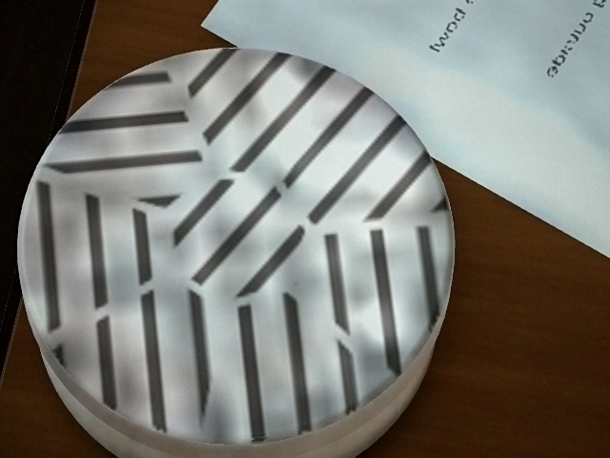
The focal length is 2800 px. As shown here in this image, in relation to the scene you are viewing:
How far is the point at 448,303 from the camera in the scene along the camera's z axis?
28.77 inches

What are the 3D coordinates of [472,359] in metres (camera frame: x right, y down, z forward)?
(0.043, 0.034, 0.724)

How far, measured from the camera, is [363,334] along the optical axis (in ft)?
2.239

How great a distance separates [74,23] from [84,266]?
29.2 cm

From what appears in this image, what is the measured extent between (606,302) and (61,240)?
145 mm

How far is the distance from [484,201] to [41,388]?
0.418 ft

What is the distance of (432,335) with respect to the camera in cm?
68.5

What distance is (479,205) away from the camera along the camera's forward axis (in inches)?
29.24

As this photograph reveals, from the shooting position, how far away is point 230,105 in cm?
70.8

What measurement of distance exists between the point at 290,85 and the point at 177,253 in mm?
54

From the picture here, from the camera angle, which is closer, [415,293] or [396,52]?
[415,293]

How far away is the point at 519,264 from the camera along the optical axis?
28.96 inches

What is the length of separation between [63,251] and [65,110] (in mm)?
93

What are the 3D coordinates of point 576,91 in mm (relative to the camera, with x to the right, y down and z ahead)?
(73, -37, 756)

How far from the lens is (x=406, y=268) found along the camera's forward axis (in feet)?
2.264

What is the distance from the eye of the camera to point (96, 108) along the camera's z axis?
707 mm

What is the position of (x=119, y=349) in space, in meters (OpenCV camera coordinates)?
(-0.045, 0.029, 0.680)

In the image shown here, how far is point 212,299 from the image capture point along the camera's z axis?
68.6 cm

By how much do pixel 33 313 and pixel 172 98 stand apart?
67 mm

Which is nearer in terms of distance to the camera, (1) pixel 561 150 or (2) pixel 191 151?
(2) pixel 191 151
